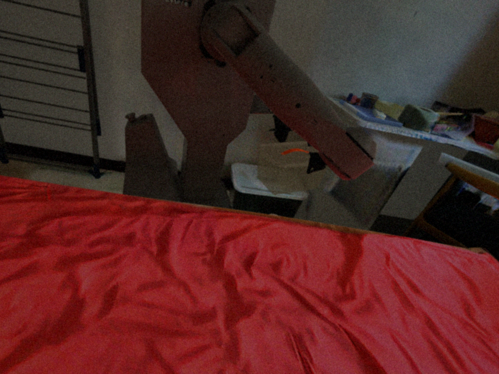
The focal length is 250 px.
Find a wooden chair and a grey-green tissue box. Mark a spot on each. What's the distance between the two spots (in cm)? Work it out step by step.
Wooden chair: at (464, 231), depth ≈ 114.4 cm
Grey-green tissue box: at (425, 121), depth ≈ 114.1 cm
Offset in the image plane ≈ 53.3 cm
Depth offset = 114.4 - 114.1 = 0.3 cm
Straight-line distance = sqrt(offset in the image plane^2 + depth offset^2) = sqrt(53.3^2 + 0.3^2) = 53.3 cm
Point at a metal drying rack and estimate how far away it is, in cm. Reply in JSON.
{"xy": [88, 66], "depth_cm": 132.4}
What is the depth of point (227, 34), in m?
0.618
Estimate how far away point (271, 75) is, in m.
0.567
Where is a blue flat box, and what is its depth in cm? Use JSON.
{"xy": [365, 115], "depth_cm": 113.6}
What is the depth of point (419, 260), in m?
0.789
